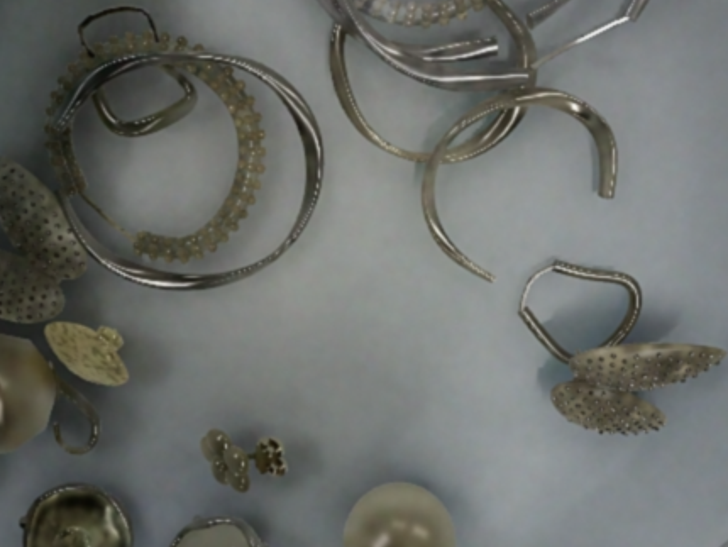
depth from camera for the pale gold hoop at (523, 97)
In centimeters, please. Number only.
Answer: 10
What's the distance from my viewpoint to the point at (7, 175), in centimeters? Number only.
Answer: 11
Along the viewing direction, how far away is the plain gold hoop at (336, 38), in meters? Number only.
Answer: 0.10
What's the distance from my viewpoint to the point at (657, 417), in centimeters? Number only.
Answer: 12
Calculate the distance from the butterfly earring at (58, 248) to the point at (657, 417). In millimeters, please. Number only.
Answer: 103
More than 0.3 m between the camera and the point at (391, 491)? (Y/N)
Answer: N
